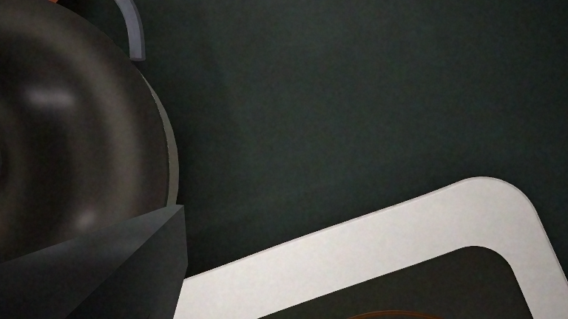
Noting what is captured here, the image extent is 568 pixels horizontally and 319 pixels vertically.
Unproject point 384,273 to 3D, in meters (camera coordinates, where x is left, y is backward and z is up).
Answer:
(-0.034, -0.216, -0.039)

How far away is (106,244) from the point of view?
0.214 feet

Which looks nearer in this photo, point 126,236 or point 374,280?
point 126,236

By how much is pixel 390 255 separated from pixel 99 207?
97mm

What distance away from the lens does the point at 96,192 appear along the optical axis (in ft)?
0.623

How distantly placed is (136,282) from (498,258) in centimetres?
17.4

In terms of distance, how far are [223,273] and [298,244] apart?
2.8 cm

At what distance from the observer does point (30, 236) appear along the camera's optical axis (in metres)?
0.187

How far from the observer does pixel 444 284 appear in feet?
0.703

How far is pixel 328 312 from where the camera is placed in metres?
0.216

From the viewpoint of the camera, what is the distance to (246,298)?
0.218 meters

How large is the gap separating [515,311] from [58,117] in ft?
0.527

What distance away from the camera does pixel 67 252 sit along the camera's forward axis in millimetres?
62

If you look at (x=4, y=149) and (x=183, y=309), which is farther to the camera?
(x=183, y=309)

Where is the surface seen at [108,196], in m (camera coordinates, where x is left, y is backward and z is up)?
(0.053, -0.191, -0.011)

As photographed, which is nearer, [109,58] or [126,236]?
[126,236]

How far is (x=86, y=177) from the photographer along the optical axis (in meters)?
0.189
